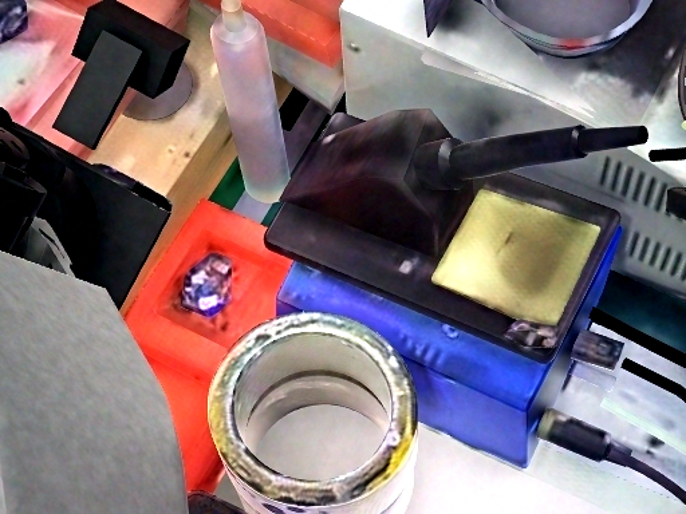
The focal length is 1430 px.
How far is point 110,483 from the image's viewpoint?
16.82 inches

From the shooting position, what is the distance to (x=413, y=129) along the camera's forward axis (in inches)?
26.46

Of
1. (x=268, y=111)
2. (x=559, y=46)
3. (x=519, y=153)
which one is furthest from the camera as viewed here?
(x=268, y=111)

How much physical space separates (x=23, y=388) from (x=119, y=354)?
5.9cm

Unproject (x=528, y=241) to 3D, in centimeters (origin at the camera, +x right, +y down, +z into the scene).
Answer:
(9.1, -0.8, 70.2)

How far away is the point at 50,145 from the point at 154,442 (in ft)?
0.803

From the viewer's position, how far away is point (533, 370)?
68.9 centimetres

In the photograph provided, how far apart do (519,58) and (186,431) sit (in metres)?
0.265

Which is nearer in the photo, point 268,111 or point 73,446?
point 73,446

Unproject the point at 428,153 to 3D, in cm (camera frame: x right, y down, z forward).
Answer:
(3.9, -4.8, 65.4)

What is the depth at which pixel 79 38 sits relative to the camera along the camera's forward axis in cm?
62.8

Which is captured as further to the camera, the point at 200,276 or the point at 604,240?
the point at 200,276

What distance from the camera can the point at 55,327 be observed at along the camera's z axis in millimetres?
458

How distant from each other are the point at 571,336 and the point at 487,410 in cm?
5.6

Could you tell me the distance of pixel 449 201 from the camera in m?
0.682

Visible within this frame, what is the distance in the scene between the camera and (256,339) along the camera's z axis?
0.685 meters

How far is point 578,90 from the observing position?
2.220 ft
